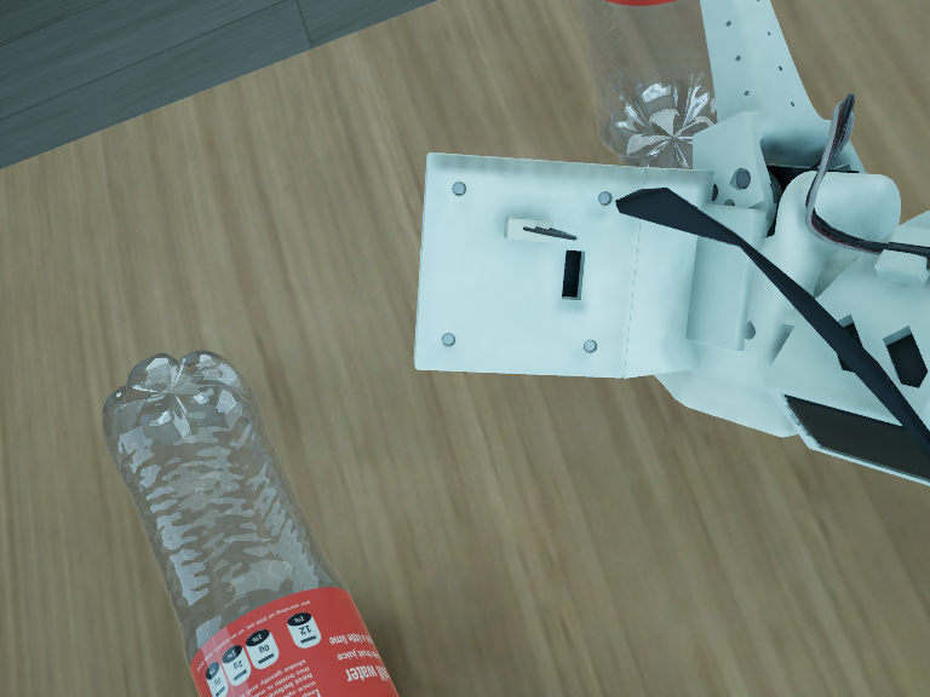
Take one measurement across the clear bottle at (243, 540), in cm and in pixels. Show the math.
Physical span ≈ 5.8 cm
Endpoints: (161, 580), (305, 512)
Span in pixels = √((305 − 161)² + (580 − 512)²) = 159 px
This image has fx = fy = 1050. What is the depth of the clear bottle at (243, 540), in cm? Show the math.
Depth = focal length × physical span ÷ span in pixels = 1050 × 5.8 ÷ 159 = 38.3 cm
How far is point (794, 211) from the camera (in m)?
0.241
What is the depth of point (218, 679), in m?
0.362
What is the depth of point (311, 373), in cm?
47.7
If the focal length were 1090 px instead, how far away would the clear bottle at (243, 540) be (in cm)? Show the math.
Depth = focal length × physical span ÷ span in pixels = 1090 × 5.8 ÷ 159 = 39.8 cm
